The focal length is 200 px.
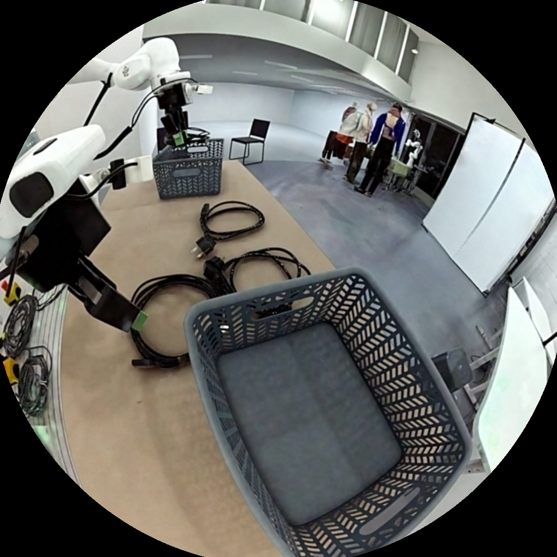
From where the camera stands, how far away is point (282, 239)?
1.521 feet

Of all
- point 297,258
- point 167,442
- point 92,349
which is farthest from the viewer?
point 297,258

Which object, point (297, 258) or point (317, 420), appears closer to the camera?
point (317, 420)

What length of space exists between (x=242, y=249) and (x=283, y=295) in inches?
9.22

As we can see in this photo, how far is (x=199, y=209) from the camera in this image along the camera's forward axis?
0.501 meters

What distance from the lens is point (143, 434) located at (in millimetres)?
165

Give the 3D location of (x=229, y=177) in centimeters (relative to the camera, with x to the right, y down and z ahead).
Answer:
(-18.6, -38.2, 67.0)

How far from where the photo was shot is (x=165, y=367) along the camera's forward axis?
9.06 inches

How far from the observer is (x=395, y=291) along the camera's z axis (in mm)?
1710

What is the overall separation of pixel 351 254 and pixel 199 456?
6.633 ft

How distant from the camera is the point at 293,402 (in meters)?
0.235

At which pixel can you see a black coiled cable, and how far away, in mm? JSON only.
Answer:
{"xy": [210, 270], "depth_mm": 325}

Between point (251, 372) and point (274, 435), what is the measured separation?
9.5 centimetres

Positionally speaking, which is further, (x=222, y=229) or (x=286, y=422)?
(x=222, y=229)

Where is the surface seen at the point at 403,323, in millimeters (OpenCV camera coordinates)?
(146, 52, 196)

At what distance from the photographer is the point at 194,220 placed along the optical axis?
18.37 inches

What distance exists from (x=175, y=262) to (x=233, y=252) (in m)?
0.125

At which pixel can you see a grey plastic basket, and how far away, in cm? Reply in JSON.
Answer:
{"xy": [307, 408], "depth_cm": 23.1}

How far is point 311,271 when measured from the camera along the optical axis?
411 millimetres
